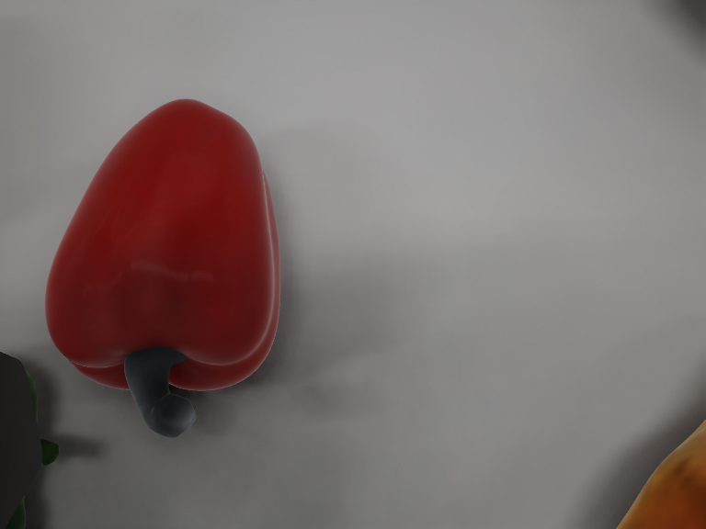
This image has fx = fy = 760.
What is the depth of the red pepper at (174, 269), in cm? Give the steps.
Real span ≈ 7.3 cm
Endpoints: (88, 378), (260, 164)
Apparent span = sqrt((260 - 88)^2 + (378 - 164)^2) = 275 px
Depth = focal length * real span / apparent span = 760 * 7.3 / 275 = 20.2 cm
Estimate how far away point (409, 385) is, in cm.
22.0
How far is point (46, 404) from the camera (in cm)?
23.1
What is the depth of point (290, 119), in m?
0.259
